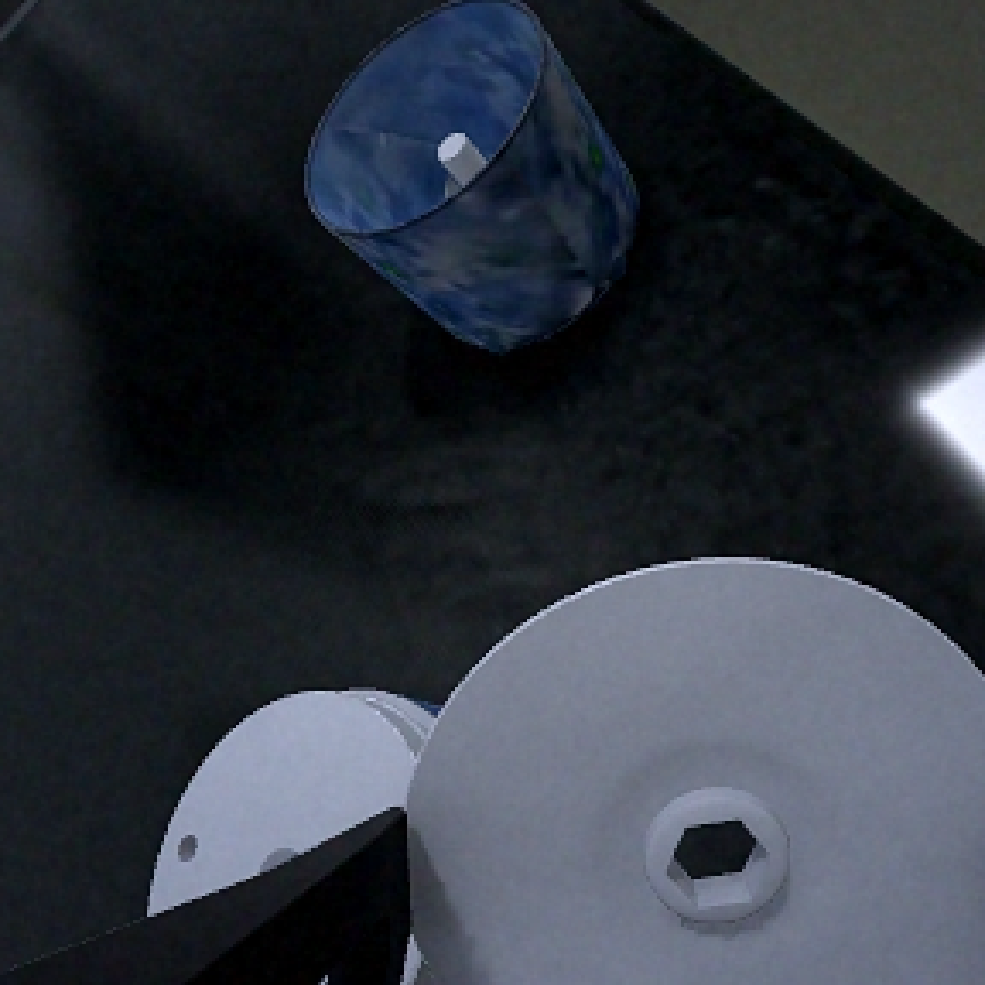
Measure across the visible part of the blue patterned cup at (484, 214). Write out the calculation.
Actual size ≈ 10.9 cm
Edge pixels: (382, 44), (554, 331)
Apparent size = √((554 - 382)² + (331 - 44)²) = 335 px
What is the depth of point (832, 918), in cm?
11.6
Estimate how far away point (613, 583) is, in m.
0.104
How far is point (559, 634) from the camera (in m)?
0.105
